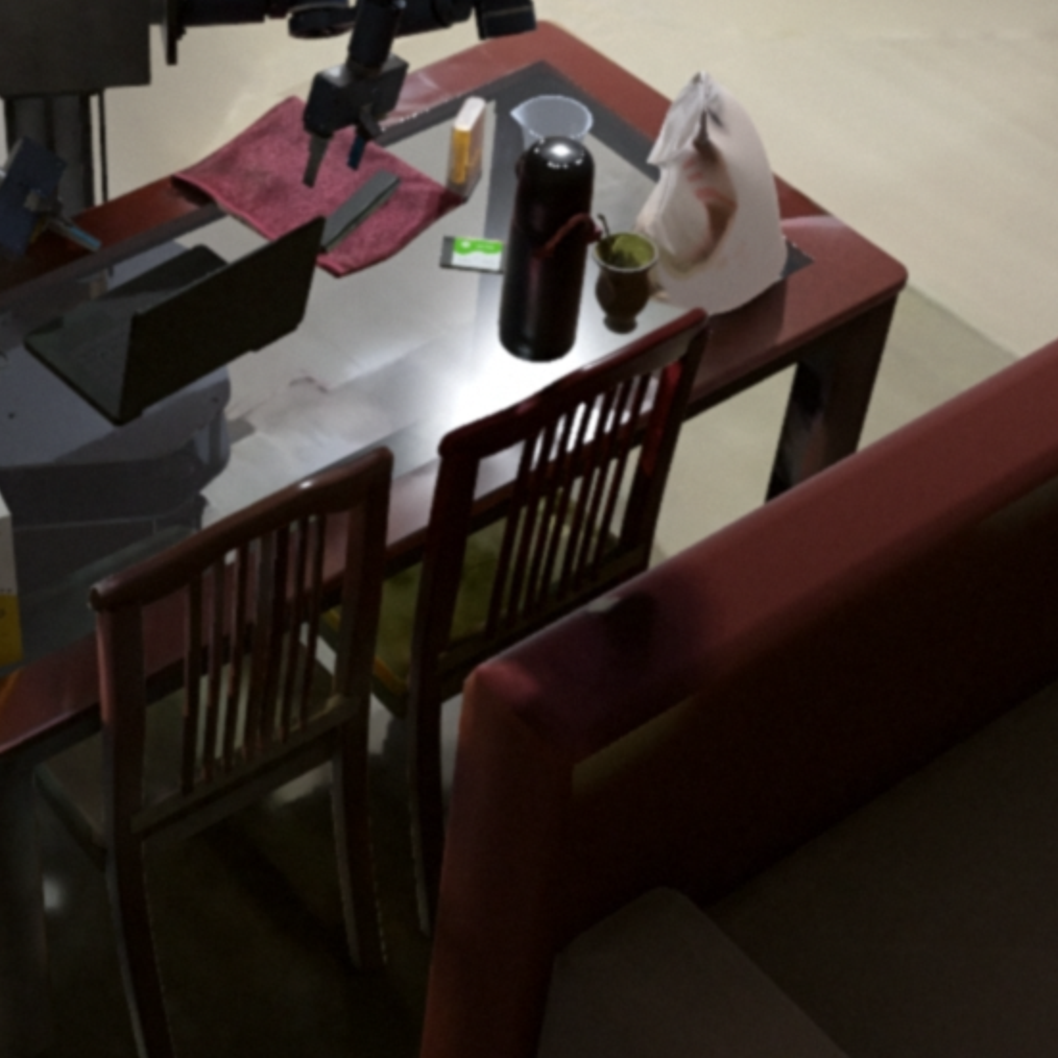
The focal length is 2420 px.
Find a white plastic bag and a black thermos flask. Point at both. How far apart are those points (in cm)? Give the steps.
White plastic bag: at (728, 219), depth ≈ 346.6 cm
Black thermos flask: at (546, 294), depth ≈ 340.3 cm
Offset in the image plane ≈ 29.1 cm
Depth offset = 346.6 − 340.3 = 6.3 cm
Straight-line distance = √(offset in the image plane² + depth offset²) = √(29.1² + 6.3²) = 29.8 cm
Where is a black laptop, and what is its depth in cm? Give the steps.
Pixel: (110, 331)
Edge pixels: (65, 384), (318, 250)
Span in the image = √((318 − 65)² + (384 − 250)²) = 286 px
Real span ≈ 40.3 cm
Depth = focal length × real span / span in the image = 2420 × 40.3 / 286 = 341.0 cm
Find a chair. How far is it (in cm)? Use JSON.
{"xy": [256, 728], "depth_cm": 322.2}
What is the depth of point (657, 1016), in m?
2.96
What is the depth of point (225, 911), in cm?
377.6
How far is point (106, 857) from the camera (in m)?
3.27
